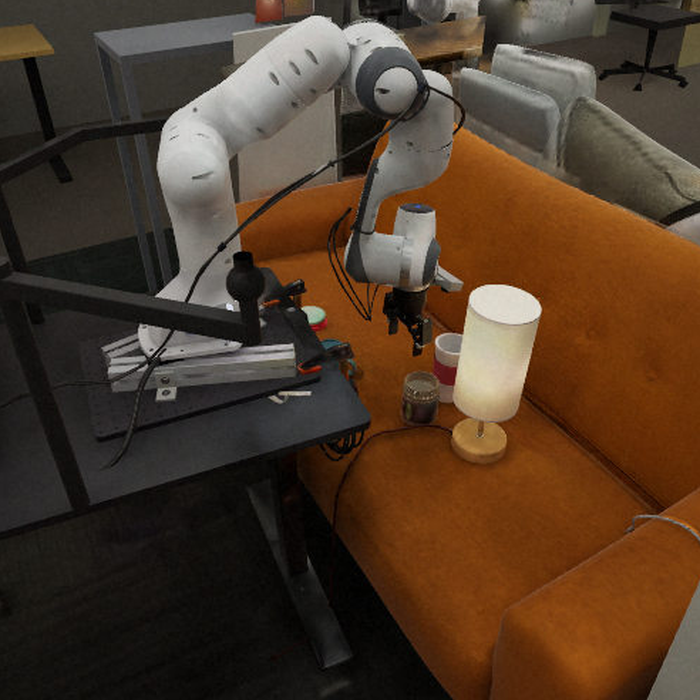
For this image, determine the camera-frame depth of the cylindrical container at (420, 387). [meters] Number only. 1.70
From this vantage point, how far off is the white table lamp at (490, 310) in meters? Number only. 1.50
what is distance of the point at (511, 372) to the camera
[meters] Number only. 1.42
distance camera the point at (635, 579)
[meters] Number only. 1.16
